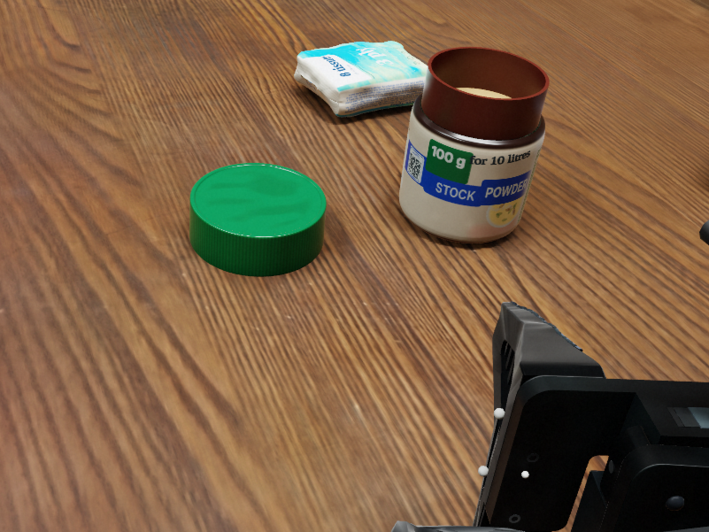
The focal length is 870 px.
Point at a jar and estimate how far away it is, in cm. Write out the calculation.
Position in the image: (473, 186)
Endpoints: (448, 240), (496, 49)
Apparent size = √((496 - 448)² + (240 - 49)²) = 197 px
True size ≈ 10.1 cm
Depth = focal length · true size / apparent size = 870 · 10.1 / 197 = 44.6 cm
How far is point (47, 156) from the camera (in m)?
0.484
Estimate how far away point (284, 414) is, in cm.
34.8
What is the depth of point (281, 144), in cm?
51.6
